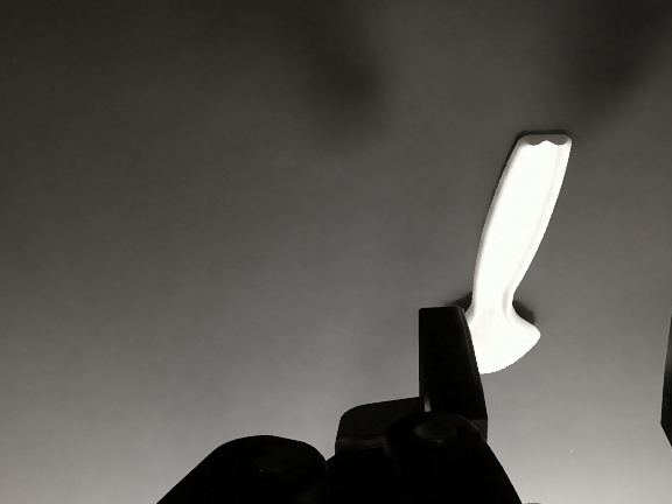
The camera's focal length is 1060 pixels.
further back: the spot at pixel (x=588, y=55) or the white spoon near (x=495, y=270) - The white spoon near (x=495, y=270).
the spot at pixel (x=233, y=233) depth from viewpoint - 0.230 m.
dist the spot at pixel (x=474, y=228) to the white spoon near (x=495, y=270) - 0.026 m.
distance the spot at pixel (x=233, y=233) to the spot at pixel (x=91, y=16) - 0.085 m.
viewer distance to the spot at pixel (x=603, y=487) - 0.594 m.
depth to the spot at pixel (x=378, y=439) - 0.132 m.
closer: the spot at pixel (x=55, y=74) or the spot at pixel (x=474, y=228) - The spot at pixel (x=55, y=74).
